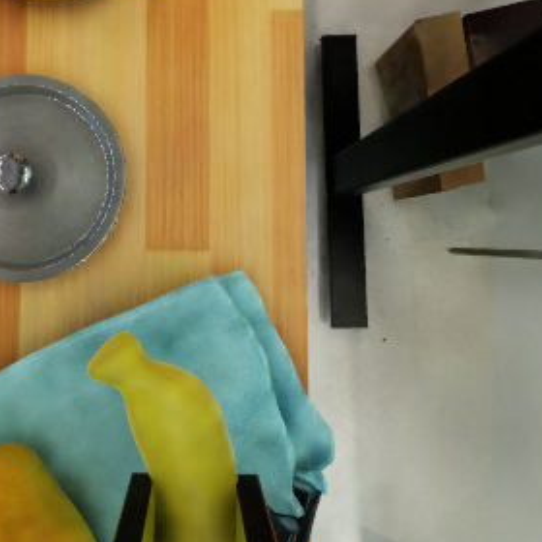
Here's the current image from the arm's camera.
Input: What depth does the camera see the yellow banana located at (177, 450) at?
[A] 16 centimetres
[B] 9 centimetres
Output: [B] 9 centimetres
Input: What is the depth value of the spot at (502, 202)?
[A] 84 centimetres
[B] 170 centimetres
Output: [A] 84 centimetres
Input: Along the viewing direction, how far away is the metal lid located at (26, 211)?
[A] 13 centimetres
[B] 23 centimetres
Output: [A] 13 centimetres
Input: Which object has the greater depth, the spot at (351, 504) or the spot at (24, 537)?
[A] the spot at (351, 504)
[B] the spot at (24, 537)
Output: [A] the spot at (351, 504)
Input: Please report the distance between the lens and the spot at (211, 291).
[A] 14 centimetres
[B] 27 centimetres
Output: [A] 14 centimetres
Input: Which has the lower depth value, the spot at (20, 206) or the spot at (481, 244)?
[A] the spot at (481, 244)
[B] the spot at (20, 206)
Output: [B] the spot at (20, 206)
